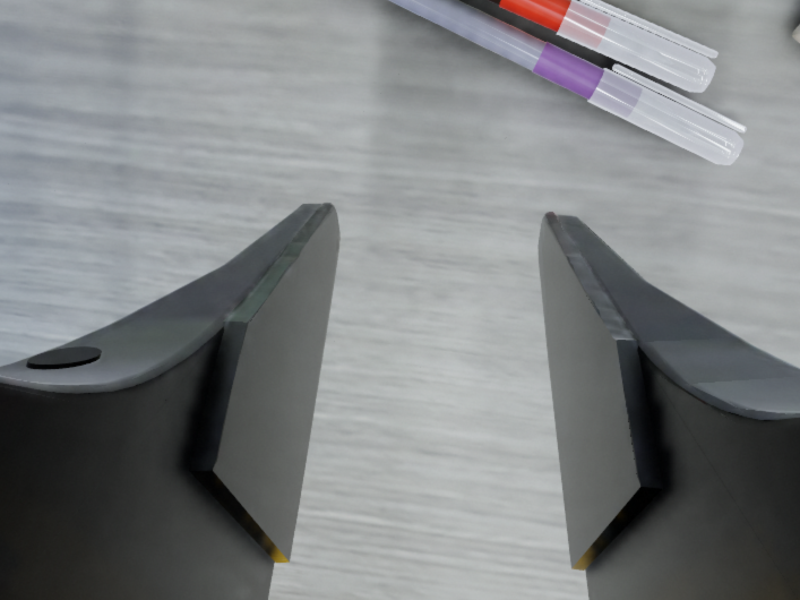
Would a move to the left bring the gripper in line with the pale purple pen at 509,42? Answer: No
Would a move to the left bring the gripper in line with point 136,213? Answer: Yes
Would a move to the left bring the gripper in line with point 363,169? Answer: Yes
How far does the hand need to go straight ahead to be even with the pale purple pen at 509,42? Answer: 0.081 m
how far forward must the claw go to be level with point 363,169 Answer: 0.063 m
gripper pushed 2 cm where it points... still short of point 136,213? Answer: Yes
